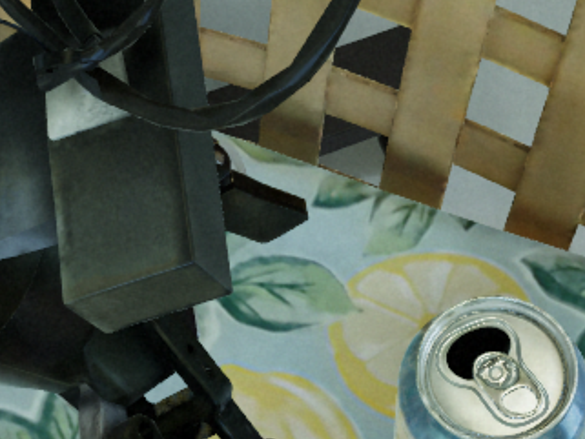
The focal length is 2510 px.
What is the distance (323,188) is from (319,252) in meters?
0.03

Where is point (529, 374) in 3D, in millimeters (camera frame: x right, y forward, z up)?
(79, 831, -51)

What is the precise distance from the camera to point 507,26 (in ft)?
3.13

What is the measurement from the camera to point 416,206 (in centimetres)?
99.2

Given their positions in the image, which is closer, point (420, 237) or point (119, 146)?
point (119, 146)

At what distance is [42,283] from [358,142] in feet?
3.68

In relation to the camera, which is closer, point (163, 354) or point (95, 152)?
point (95, 152)

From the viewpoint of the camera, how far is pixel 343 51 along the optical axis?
5.881ft

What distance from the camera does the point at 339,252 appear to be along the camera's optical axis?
98.6 centimetres

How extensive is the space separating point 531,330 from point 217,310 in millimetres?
175

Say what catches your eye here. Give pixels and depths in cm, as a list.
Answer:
- drink can (482, 390): 82.9 cm

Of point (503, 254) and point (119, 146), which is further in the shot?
point (503, 254)

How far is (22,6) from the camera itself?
63.4cm

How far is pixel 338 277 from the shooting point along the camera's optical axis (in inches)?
38.61

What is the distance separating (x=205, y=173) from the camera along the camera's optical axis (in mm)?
624

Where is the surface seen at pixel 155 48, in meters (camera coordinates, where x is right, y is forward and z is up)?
(-0.034, 0.628, 0.043)

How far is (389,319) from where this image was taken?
97.2 centimetres

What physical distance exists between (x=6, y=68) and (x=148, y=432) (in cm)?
11.6
